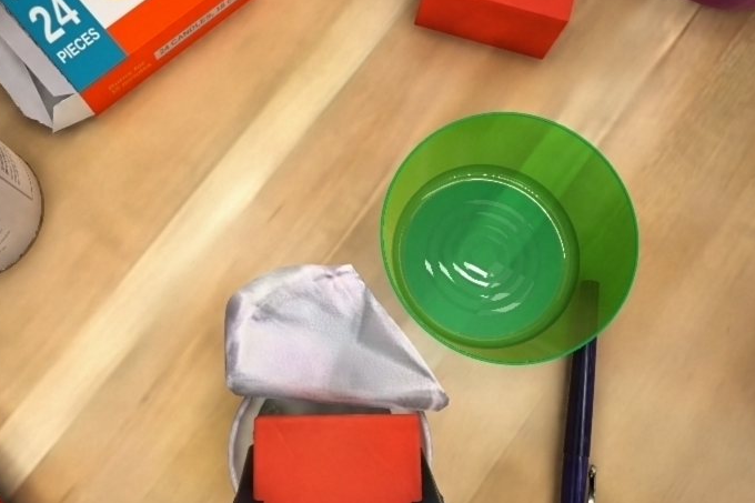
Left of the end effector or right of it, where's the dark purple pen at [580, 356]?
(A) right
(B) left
(A) right
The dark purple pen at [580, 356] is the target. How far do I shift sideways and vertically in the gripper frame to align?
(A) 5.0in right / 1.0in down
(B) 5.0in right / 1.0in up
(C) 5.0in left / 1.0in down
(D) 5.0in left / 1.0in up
(A) 5.0in right / 1.0in down
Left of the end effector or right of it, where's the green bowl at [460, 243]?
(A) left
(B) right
(B) right
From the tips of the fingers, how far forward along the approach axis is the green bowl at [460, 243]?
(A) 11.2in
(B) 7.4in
(B) 7.4in
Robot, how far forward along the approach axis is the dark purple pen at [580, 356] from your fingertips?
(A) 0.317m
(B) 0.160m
(B) 0.160m
